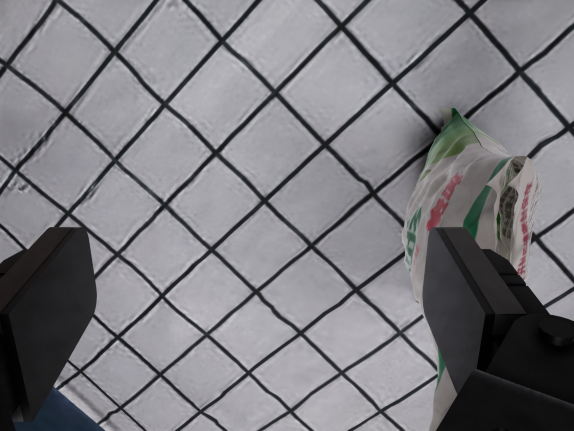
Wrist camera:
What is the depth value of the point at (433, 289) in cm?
12.3
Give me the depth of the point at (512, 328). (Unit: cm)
8.5
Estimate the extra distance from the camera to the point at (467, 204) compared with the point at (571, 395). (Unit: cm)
11.6
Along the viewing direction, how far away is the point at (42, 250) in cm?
11.1
